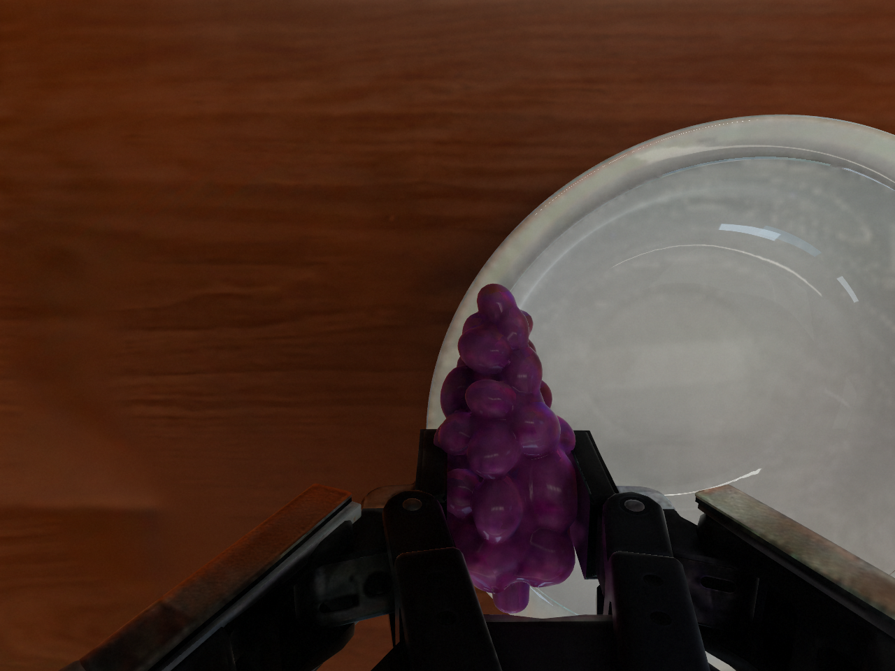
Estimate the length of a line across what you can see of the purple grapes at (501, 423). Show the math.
Physical size ≈ 7.3 cm
Edges: (479, 291), (529, 589)
Size in the image = √((529 - 479)² + (589 - 291)²) = 302 px
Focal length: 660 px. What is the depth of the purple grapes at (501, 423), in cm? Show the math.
Distance from the camera = focal length · physical size / size in the image = 660 · 7.3 / 302 = 16.0 cm
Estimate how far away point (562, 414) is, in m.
0.289
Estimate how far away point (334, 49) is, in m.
0.252
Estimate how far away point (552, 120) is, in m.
0.260
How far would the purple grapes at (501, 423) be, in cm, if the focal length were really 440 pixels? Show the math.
Distance from the camera = focal length · physical size / size in the image = 440 · 7.3 / 302 = 10.6 cm
